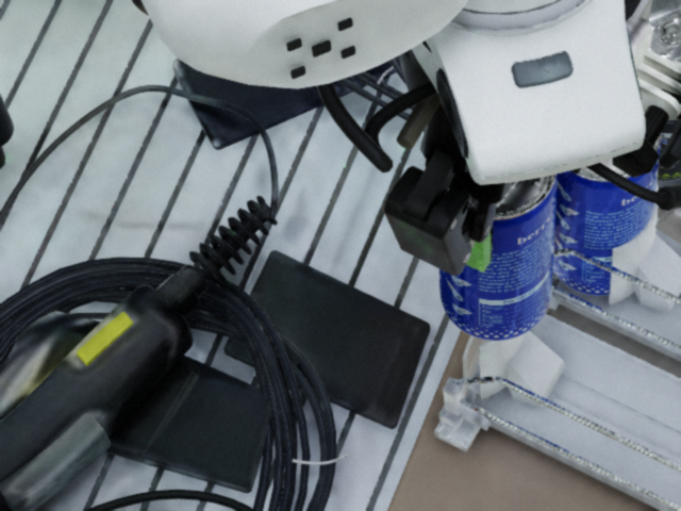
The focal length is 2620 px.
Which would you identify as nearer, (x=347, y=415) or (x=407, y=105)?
(x=407, y=105)

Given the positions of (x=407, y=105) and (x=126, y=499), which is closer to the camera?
(x=407, y=105)

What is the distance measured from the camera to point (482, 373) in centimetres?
127.9

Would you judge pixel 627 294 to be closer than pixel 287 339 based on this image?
Yes

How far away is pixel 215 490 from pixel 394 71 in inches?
11.20

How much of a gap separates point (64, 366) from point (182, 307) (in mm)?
73

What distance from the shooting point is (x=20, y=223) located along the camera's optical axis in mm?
1538

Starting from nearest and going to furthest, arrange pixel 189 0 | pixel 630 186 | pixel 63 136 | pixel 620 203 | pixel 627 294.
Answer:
pixel 189 0 < pixel 630 186 < pixel 620 203 < pixel 627 294 < pixel 63 136

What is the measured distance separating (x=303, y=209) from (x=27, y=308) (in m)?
0.171

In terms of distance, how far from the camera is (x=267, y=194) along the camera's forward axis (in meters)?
1.539

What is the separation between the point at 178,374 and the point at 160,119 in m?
0.173

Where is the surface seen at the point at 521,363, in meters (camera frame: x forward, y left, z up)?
(1.289, -0.089, -0.053)

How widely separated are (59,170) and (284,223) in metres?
0.140

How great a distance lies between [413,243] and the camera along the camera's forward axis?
1051mm

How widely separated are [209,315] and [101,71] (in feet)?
0.591

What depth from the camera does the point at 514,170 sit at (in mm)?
924

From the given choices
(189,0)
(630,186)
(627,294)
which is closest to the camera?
(189,0)

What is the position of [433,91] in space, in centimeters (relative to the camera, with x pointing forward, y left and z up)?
(96.3, -3.4, 6.1)

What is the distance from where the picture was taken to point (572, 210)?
4.095 feet

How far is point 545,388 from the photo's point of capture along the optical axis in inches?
51.13

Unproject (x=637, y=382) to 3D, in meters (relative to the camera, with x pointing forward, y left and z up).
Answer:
(1.308, -0.149, -0.064)

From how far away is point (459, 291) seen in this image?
3.858ft

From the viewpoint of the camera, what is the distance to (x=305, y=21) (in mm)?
841
